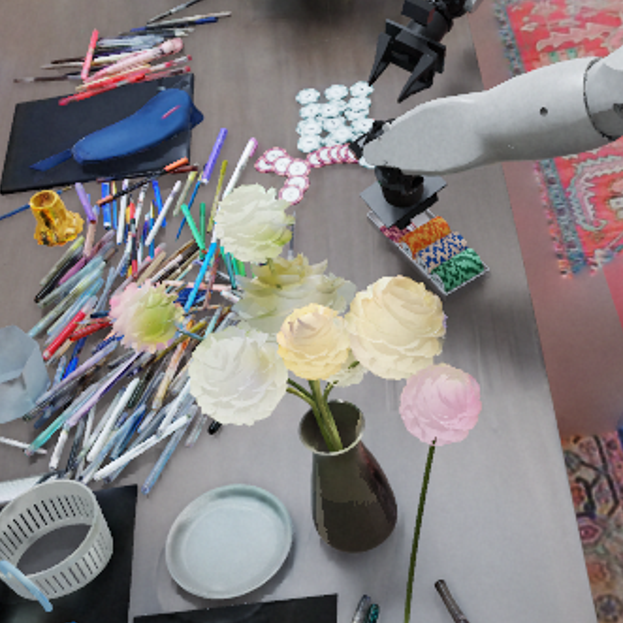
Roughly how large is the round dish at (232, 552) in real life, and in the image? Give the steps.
Physical size: about 15.6 cm
Edges: (182, 588), (274, 496)
Size in pixels = sqrt((274 - 182)^2 + (588 - 496)^2) = 130 px
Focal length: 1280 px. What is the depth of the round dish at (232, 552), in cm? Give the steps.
Distance = focal length * physical size / size in pixels = 1280 * 15.6 / 130 = 153.6 cm
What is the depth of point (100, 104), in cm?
218.2
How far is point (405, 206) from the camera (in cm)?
173.7
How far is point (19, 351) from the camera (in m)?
1.79
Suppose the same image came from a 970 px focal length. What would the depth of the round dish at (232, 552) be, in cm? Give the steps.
Distance = focal length * physical size / size in pixels = 970 * 15.6 / 130 = 116.4 cm
